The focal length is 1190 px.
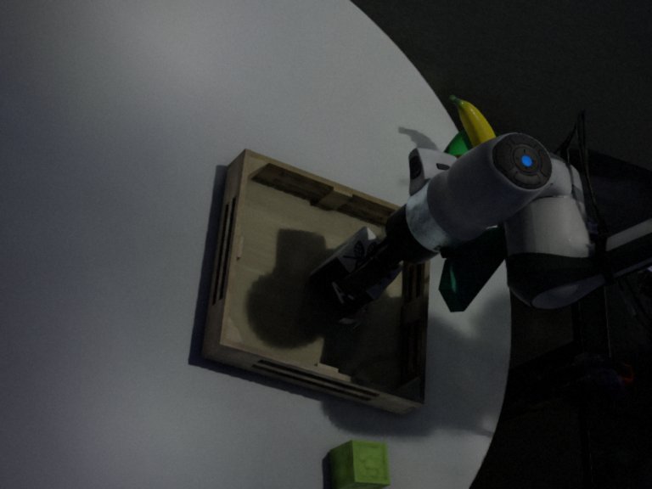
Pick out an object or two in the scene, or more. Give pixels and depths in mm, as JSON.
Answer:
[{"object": "yellow banana", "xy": [469, 116], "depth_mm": 1717}]

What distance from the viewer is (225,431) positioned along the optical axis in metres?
1.45

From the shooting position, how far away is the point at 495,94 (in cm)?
305.5

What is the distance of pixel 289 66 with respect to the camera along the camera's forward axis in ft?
5.67

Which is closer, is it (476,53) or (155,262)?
(155,262)

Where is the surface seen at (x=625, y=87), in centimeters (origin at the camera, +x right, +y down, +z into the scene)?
(84.3, -44.1, 334.4)

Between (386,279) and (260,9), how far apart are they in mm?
465

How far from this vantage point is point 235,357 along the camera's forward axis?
4.802 ft

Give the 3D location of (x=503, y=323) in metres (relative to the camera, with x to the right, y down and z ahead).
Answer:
(0.262, 0.117, 1.750)

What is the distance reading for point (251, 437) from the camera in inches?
57.67

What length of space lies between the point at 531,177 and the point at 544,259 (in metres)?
0.10

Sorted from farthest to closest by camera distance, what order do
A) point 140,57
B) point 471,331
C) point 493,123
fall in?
point 493,123, point 471,331, point 140,57

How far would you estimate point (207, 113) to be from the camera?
1.62m

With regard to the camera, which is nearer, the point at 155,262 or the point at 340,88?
the point at 155,262

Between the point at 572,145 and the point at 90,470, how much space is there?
3.209 feet

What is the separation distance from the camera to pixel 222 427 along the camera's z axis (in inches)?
57.06

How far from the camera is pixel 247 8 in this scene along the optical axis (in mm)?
1730

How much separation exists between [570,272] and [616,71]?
2165mm
